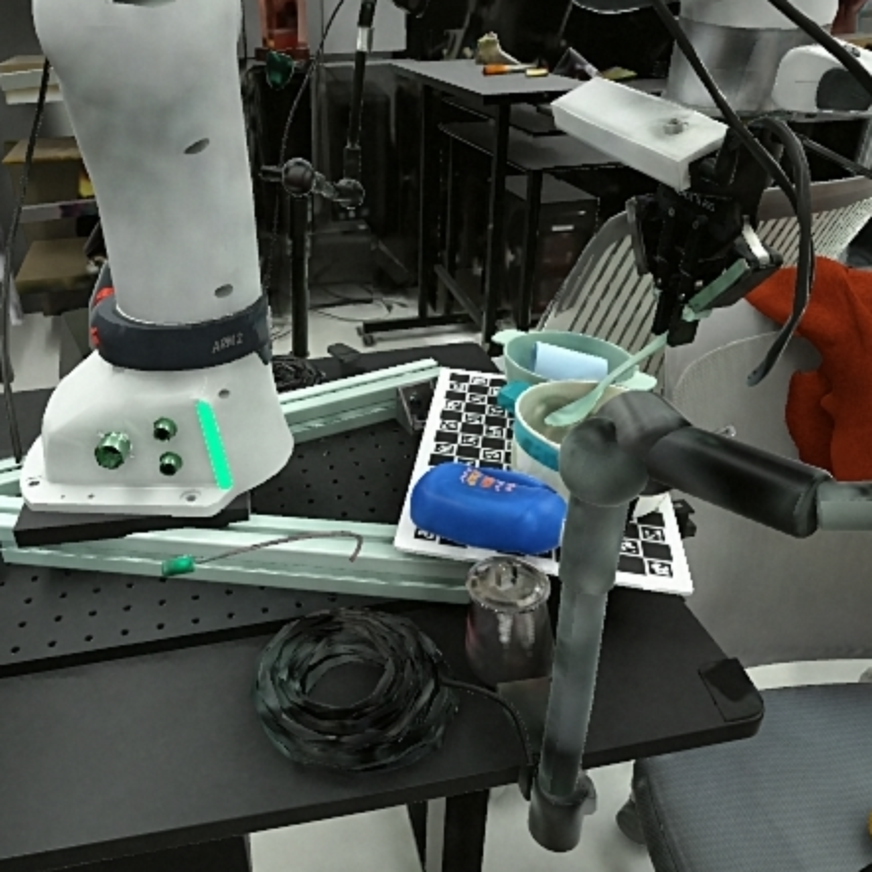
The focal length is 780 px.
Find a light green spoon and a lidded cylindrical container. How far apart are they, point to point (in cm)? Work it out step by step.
Light green spoon: at (573, 417), depth ≈ 62.5 cm
Lidded cylindrical container: at (523, 581), depth ≈ 49.8 cm
Difference across the image ≈ 12.5 cm
Depth difference = 62.5 − 49.8 = 12.7 cm
Distance = √(difference across the image² + depth difference²) = √(12.5² + 12.7²) = 17.8 cm
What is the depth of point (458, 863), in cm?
96.0
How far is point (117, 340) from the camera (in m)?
0.560
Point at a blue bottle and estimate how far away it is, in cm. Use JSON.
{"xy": [511, 498], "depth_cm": 53.2}
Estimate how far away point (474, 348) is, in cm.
98.7
